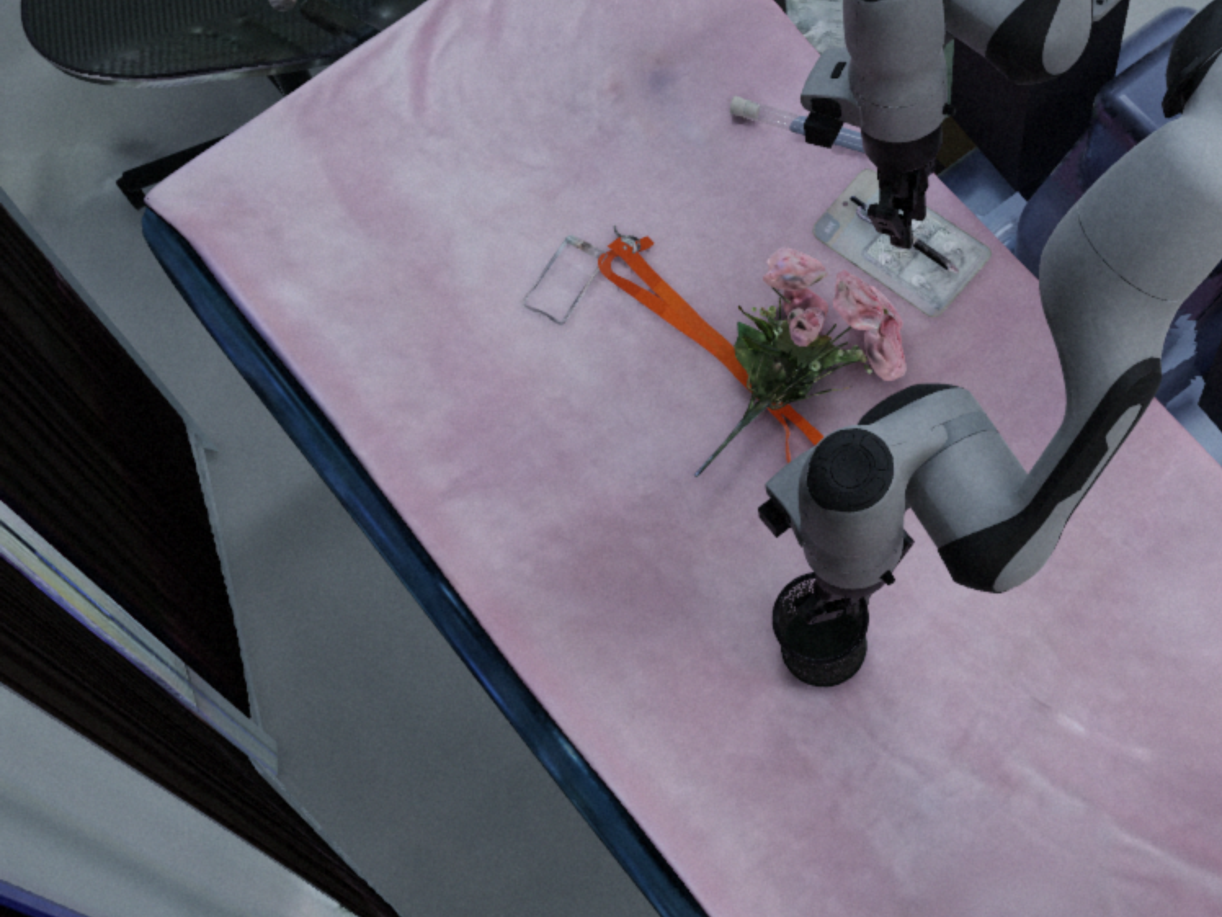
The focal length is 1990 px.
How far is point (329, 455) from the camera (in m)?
2.046
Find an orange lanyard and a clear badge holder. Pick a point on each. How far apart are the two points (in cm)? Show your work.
Orange lanyard: pixel (631, 249), depth ≈ 211.3 cm
Clear badge holder: pixel (551, 299), depth ≈ 210.0 cm
Difference in the image plane ≈ 10.0 cm
Depth difference = 211.3 − 210.0 = 1.3 cm
Straight-line distance = √(difference in the image plane² + depth difference²) = √(10.0² + 1.3²) = 10.1 cm
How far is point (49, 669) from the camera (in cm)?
148.2
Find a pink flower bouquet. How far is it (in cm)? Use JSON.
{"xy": [783, 373], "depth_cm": 204.8}
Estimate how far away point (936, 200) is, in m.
2.135
